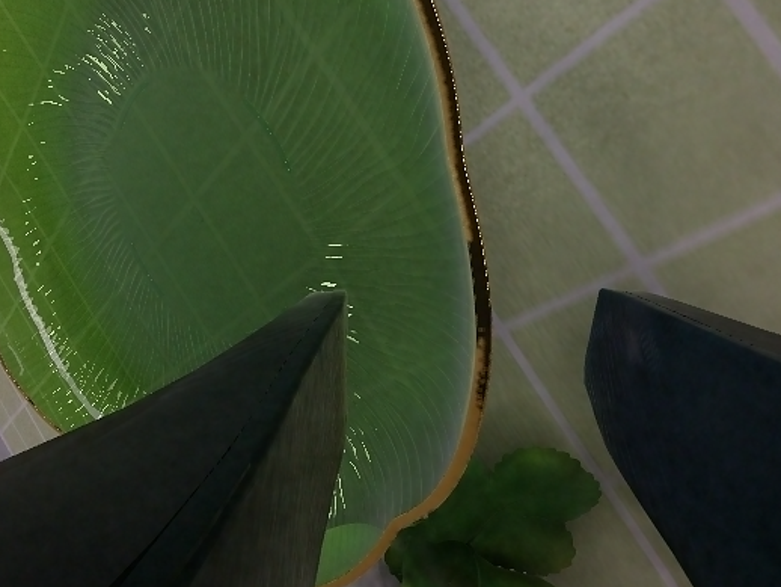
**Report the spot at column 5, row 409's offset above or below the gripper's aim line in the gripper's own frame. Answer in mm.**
down 189 mm

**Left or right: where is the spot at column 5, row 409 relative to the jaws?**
left

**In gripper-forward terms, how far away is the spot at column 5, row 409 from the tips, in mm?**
218 mm

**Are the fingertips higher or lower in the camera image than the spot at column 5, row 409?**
higher

